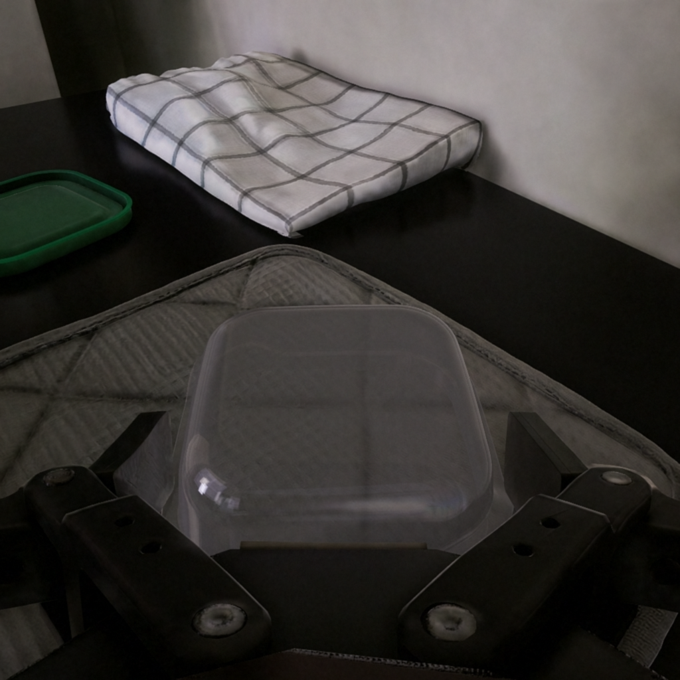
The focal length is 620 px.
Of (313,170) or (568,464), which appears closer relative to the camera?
(568,464)

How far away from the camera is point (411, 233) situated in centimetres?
31.0

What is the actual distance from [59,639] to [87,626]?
0.79 inches

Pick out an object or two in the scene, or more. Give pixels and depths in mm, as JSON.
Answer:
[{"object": "green lid", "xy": [63, 216], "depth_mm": 313}, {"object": "white checked cloth", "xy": [309, 161], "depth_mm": 350}]

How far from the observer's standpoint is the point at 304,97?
42.9cm

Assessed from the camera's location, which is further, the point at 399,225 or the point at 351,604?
the point at 399,225

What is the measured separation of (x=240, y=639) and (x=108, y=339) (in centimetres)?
17.9

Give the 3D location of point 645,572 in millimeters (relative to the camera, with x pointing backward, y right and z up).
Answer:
(-107, 53, -40)

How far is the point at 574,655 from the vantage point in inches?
2.84

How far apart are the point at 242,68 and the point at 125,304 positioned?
0.889 feet

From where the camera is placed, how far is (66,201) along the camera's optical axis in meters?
0.33

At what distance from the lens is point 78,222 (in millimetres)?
308

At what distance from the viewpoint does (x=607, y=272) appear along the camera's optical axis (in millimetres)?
281

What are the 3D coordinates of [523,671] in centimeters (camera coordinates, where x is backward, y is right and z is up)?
(-6.9, 2.1, -3.7)

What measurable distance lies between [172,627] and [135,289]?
8.82 inches

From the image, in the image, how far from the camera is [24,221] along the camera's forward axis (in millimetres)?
309

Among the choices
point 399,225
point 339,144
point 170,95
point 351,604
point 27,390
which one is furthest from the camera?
point 170,95

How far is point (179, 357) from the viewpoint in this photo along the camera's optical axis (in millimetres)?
216
